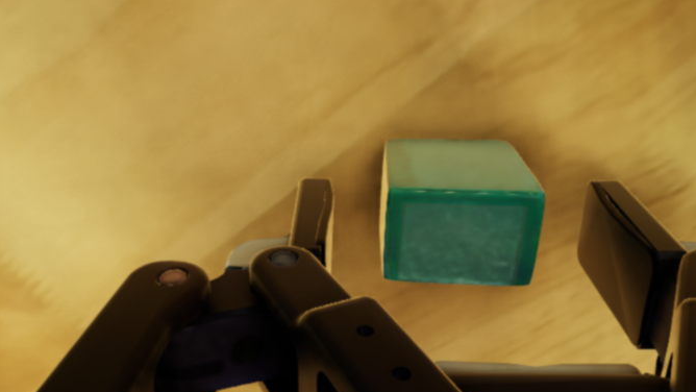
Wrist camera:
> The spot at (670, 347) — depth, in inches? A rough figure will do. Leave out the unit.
4
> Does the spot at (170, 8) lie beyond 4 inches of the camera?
yes
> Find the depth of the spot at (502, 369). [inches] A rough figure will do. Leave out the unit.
4
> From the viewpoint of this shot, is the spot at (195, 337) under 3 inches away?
no
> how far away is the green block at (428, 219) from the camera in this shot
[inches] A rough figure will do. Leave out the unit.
6
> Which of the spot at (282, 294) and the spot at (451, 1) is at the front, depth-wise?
spot at (282, 294)
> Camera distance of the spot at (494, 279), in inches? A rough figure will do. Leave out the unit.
6
